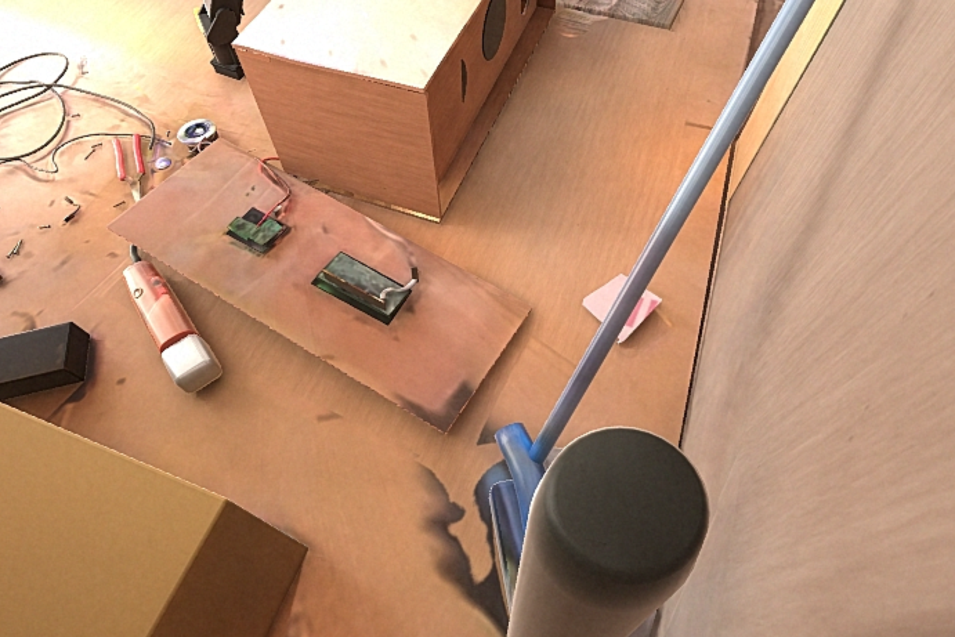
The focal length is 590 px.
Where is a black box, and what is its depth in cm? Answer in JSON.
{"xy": [26, 358], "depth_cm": 84.7}
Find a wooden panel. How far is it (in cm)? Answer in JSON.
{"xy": [390, 296], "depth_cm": 87.1}
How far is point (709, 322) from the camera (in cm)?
87.0
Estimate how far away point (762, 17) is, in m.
1.286
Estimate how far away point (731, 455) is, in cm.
59.3
